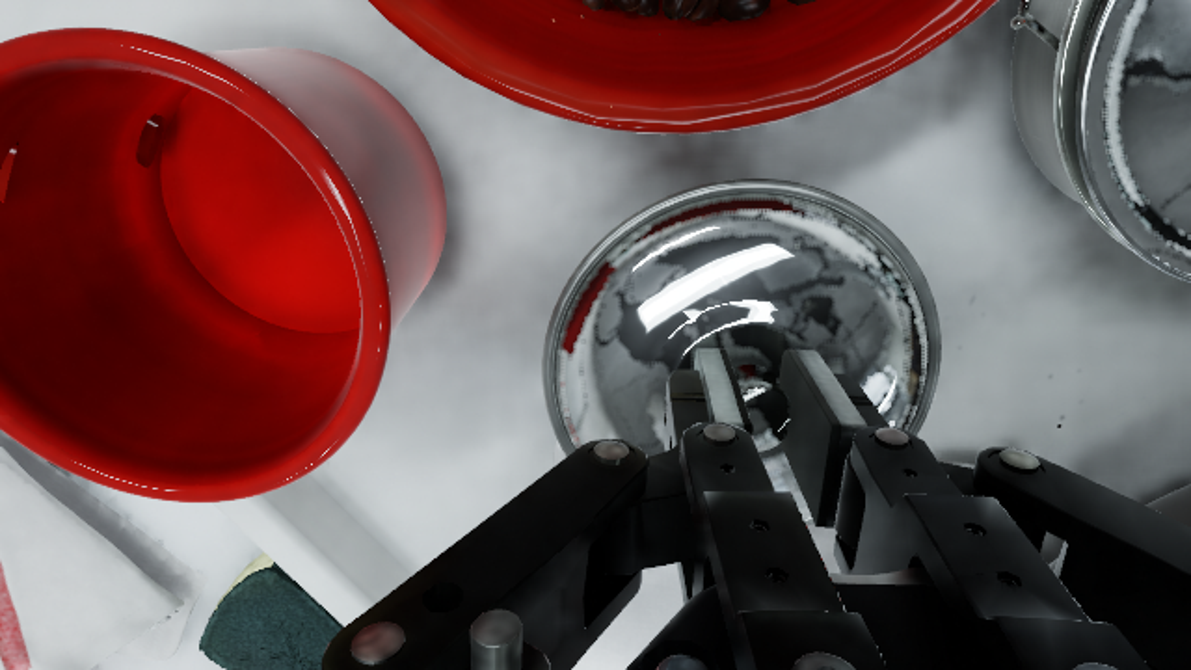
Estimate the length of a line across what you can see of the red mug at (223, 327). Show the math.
Physical size ≈ 8.8 cm
Edge pixels: (223, 50), (223, 502)
Size in the image = 502 - 50 = 452 px
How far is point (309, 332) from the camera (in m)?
0.223
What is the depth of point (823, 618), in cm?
7.6
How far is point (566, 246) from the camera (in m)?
0.212
